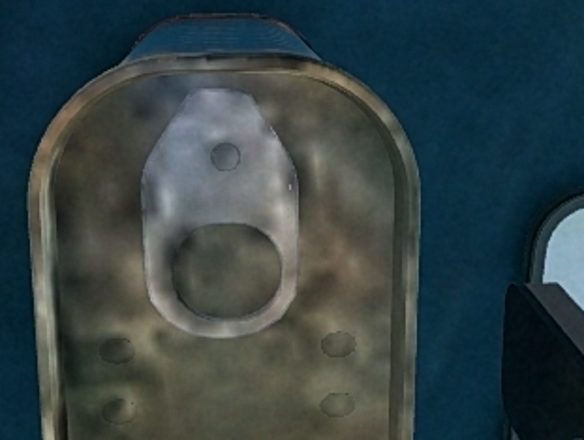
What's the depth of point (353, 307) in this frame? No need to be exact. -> I'd say 0.13 meters.
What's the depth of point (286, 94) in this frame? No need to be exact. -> I'd say 0.12 meters.
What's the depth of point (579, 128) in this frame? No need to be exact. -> I'd say 0.22 meters.
